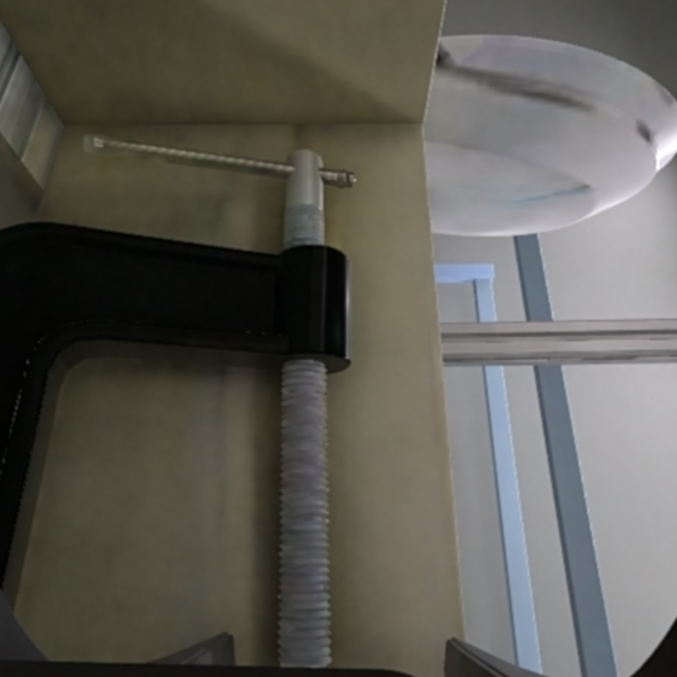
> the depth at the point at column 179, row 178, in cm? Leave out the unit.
23.5
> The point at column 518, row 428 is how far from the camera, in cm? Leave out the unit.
183.5
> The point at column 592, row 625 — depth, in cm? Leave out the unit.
108.5
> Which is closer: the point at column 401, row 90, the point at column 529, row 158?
point at column 401, row 90
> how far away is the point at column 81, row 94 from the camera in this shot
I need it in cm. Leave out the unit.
23.1
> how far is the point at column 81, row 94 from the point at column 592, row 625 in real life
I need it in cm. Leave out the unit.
122.6
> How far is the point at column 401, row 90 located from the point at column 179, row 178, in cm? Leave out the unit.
10.3
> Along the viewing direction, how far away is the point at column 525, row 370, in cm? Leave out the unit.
192.5
